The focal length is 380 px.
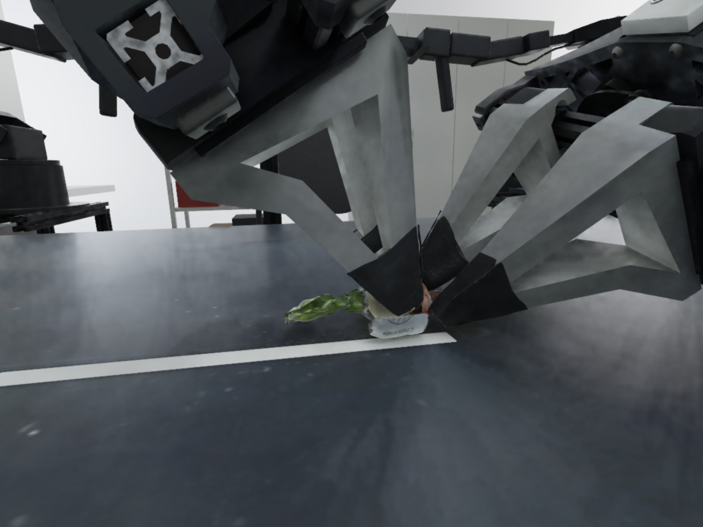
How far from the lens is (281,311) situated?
167 mm

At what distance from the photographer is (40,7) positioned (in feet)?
0.269

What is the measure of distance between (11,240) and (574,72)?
1.515ft

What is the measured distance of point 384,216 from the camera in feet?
0.373

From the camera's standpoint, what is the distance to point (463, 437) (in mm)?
88

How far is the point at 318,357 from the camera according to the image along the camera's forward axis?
4.97 inches

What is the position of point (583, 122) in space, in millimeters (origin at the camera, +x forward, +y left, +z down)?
(142, -87, -53)

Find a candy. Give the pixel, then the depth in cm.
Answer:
(386, 329), 13.1 cm

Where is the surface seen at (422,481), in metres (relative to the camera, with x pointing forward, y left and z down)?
(0.076, -0.014, 0.043)

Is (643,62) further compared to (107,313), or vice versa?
(107,313)

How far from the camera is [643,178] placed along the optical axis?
0.336 ft

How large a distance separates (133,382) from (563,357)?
0.132 meters

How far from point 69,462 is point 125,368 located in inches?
1.63

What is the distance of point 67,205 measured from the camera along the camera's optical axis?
0.602 meters

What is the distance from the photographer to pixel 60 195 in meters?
0.603

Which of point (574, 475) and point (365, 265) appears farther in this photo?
point (365, 265)

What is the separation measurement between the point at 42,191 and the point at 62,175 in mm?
46

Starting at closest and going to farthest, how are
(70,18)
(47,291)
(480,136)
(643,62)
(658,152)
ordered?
(70,18)
(658,152)
(643,62)
(480,136)
(47,291)
